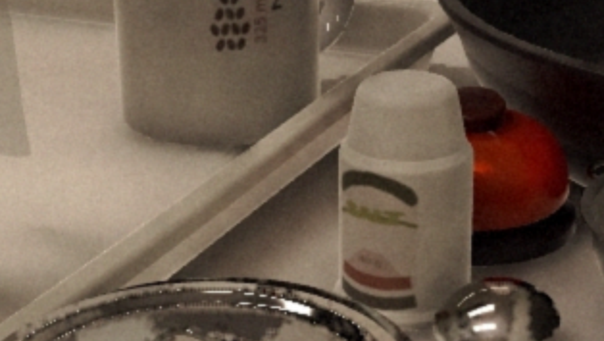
the silver ladle seen at (476, 309) z distance from camera - 41 centimeters
estimated depth of the mug seen at (224, 39) - 55 centimeters
camera range to point (125, 320) - 36 centimeters
viewer distance to point (106, 326) - 35 centimeters
point (506, 24) or point (6, 278) farther away - point (506, 24)
closest between point (595, 193) and point (333, 112) - point (595, 193)
